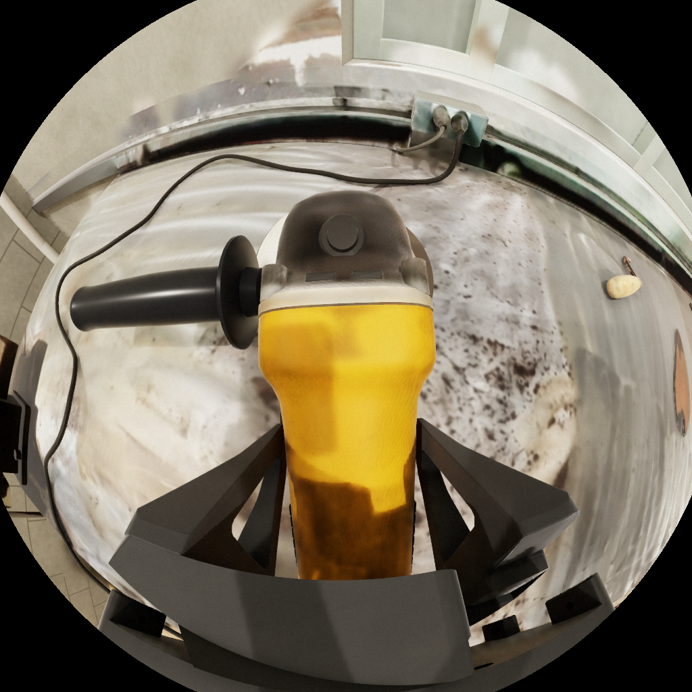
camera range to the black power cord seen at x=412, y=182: 27.5 centimetres.
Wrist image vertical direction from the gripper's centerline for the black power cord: Up.
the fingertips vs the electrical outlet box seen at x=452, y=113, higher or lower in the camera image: Lower.
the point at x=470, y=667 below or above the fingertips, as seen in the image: Below.
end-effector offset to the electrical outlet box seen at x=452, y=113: Right by 13.6 centimetres, then up by 26.2 centimetres, then forward by 22.9 centimetres.
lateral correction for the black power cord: Right.
